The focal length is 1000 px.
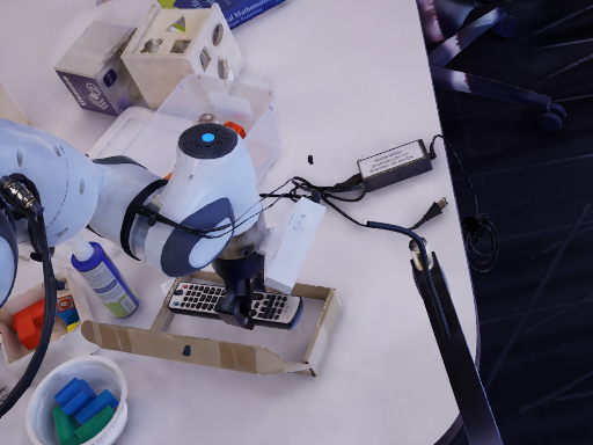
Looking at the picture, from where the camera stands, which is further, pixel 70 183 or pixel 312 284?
pixel 312 284

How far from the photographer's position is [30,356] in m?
1.48

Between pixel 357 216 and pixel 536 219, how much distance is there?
3.145ft

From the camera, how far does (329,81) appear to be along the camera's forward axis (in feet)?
5.77

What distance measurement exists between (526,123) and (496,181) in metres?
0.20

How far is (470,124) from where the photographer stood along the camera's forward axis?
8.636 feet

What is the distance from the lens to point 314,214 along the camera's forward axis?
1282 millimetres

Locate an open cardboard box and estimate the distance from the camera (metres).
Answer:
[123,341], 1.321 metres

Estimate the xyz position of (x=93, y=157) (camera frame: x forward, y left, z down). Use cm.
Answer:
(180.7, 36.8, -11.8)

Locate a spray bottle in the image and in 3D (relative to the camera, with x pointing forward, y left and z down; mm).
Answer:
(115, 289), at (1504, 273, 100)

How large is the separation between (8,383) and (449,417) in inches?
27.40

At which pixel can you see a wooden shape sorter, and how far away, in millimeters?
[158,77], 1760 millimeters

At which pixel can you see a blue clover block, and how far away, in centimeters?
(74,393), 141.2 centimeters

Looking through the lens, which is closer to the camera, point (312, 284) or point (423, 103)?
point (312, 284)

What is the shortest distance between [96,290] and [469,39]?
151.4 centimetres

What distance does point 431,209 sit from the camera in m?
1.48

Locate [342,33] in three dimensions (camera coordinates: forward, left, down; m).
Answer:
(1.832, -0.084, -0.348)

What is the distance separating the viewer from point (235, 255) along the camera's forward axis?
1240 millimetres

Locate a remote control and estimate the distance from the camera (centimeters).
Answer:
(264, 315), 137.9 centimeters

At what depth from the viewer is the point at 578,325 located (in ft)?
7.09

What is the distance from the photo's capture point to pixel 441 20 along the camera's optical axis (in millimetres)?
2179
